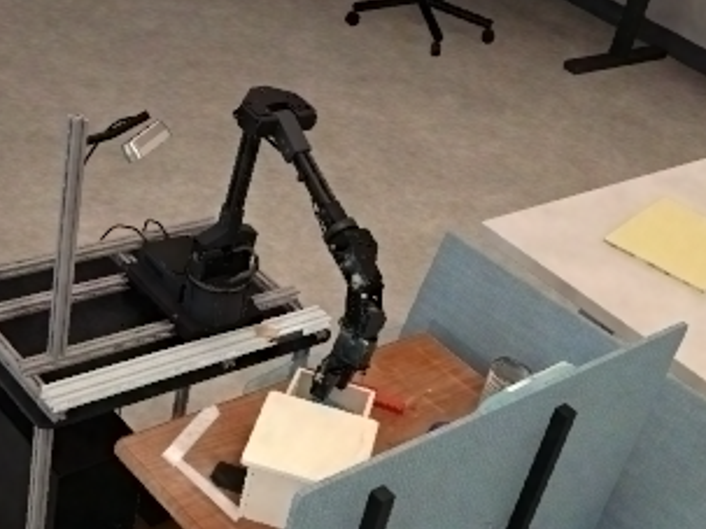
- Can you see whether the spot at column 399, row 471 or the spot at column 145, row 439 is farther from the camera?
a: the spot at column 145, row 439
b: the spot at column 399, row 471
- a
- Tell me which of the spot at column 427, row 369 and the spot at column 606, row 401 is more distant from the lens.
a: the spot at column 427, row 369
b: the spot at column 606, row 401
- a
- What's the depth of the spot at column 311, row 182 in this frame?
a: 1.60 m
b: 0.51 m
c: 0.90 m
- a
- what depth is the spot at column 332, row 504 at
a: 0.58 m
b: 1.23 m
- b
